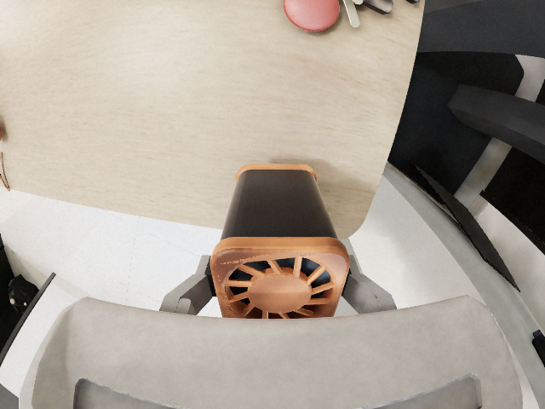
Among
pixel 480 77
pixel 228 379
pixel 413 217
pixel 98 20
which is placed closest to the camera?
pixel 228 379

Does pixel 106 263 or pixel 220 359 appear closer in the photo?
pixel 220 359

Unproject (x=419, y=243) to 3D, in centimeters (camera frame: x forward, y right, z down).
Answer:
(32.2, 22.6, 6.0)

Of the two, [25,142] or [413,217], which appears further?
[413,217]

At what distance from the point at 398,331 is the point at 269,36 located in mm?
198

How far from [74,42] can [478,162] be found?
1.564 meters

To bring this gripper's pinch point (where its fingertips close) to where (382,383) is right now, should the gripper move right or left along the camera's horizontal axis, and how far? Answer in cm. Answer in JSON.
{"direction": "right", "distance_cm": 3.2}

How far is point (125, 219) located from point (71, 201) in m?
1.078

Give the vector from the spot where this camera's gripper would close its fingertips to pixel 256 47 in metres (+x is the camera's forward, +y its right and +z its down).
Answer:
(0.022, -0.015, -0.153)

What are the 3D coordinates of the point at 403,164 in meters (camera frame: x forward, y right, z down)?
(0.995, 0.603, -0.186)

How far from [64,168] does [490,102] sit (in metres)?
1.195

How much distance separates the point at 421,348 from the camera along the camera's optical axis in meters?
0.066

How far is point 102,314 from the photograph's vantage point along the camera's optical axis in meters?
0.076

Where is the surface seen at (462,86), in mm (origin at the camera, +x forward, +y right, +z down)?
(760, 857, -531)

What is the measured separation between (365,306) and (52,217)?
1.841 meters

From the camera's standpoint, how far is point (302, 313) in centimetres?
10.9

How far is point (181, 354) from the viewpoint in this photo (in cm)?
6.8

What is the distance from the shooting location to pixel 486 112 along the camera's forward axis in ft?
2.018

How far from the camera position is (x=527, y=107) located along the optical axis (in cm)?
43.3

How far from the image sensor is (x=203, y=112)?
0.599 ft

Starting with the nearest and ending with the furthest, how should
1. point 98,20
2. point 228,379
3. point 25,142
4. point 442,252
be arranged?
point 228,379 → point 98,20 → point 25,142 → point 442,252

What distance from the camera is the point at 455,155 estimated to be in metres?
0.962

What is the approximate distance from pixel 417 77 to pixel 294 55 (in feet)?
3.167

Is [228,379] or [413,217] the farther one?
[413,217]

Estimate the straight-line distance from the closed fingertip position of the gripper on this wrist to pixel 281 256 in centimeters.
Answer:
4.7

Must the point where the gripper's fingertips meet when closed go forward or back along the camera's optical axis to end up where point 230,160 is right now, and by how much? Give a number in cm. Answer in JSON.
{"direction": "forward", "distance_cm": 6.9}

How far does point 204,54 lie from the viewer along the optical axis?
6.24 inches
